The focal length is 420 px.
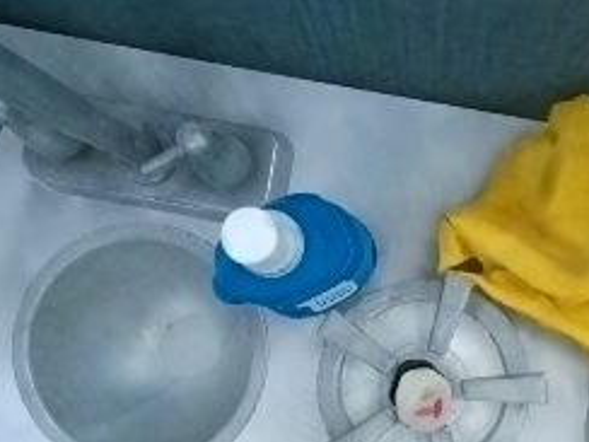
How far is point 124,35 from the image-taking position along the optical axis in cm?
31.3

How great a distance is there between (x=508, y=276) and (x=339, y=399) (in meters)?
0.123

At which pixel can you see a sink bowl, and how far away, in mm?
[187, 387], 333 mm

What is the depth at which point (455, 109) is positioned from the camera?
262 mm

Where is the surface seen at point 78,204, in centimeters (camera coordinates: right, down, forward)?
(-12.5, -0.4, 31.6)

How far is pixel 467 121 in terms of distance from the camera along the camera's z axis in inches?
10.19

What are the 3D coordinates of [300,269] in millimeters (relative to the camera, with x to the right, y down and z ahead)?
(5, 20, 168)

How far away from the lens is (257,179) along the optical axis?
27.2 centimetres

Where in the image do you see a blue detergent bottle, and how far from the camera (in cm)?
(331, 254), 17.6 cm

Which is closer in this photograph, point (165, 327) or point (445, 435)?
point (445, 435)

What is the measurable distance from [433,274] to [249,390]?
0.443ft

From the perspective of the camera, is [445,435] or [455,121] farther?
[455,121]

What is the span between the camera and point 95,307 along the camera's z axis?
13.24 inches

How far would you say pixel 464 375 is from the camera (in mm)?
221

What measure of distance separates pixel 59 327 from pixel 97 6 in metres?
0.194

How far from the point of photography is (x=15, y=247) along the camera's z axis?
1.057 ft

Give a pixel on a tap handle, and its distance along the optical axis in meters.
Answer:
(218,148), 0.246 meters

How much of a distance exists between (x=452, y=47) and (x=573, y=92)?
0.231ft

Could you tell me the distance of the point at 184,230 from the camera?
0.294 metres

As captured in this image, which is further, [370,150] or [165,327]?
[165,327]
